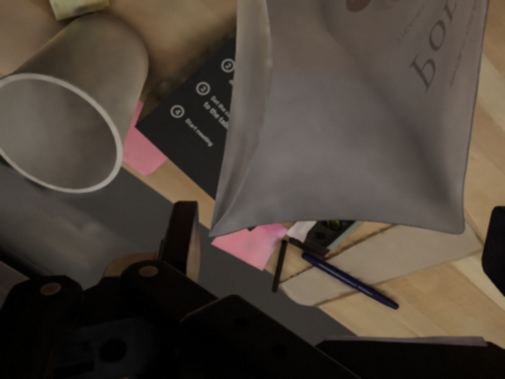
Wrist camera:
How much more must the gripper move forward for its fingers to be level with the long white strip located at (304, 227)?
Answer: 334 mm.
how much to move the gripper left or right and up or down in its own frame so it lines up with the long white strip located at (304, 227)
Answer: 33 mm right / 177 mm down.
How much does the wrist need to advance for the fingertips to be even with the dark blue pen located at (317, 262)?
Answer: 365 mm.
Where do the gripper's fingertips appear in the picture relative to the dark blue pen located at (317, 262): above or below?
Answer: Above.
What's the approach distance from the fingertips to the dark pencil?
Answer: 370 mm.
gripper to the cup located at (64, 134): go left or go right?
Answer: Left.
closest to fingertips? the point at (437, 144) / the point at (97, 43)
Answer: The point at (437, 144).
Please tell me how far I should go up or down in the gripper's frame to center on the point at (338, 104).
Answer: 18 mm up.
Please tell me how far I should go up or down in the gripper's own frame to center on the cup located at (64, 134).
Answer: 59 mm down.
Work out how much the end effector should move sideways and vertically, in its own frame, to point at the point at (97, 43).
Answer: 137 mm left / 16 mm up.
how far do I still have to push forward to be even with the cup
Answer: 278 mm.
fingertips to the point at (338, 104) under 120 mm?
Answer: Yep.
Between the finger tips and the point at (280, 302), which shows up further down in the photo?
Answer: The point at (280, 302).
